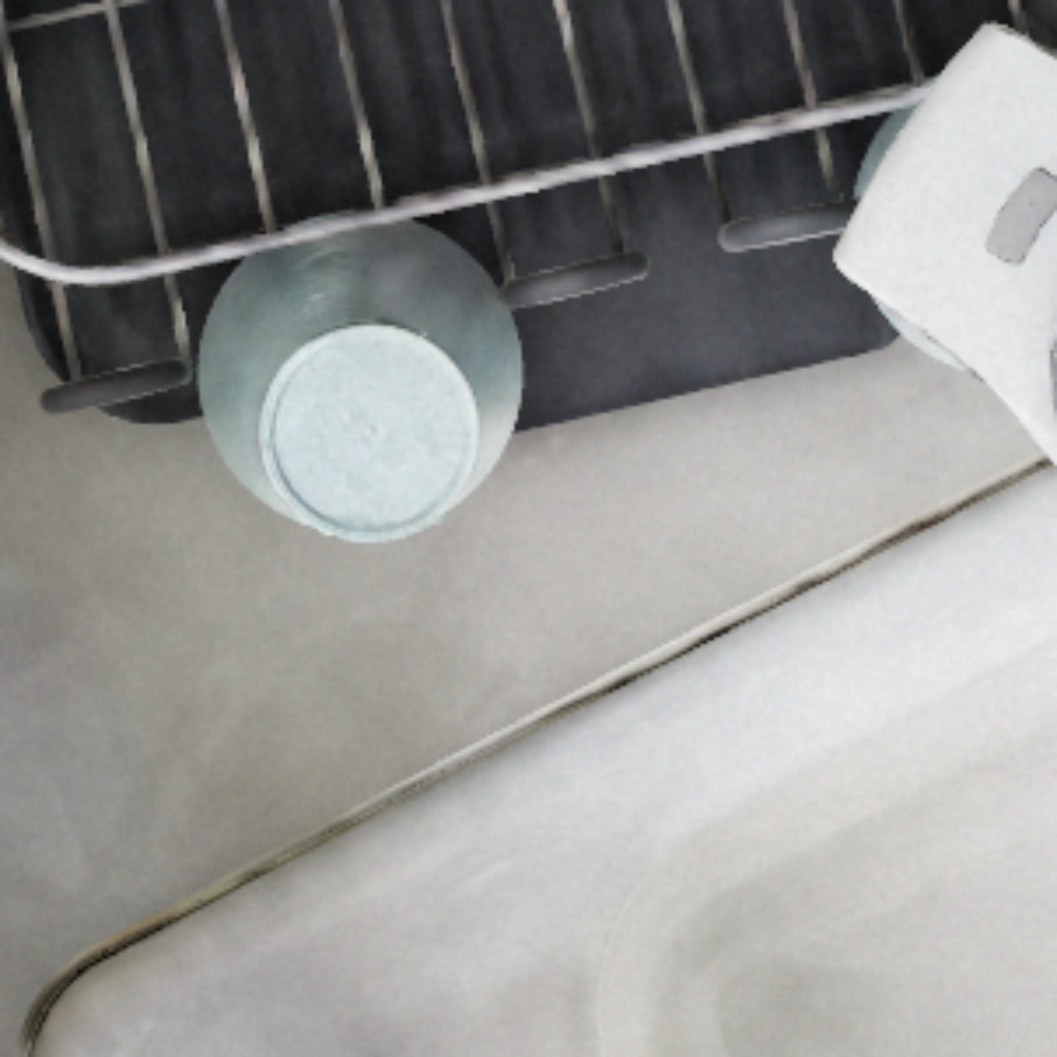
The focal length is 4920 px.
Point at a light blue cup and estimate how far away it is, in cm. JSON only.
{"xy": [348, 337], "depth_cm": 121.5}
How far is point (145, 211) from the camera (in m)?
1.378
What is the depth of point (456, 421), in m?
1.218
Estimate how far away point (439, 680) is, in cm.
137.4
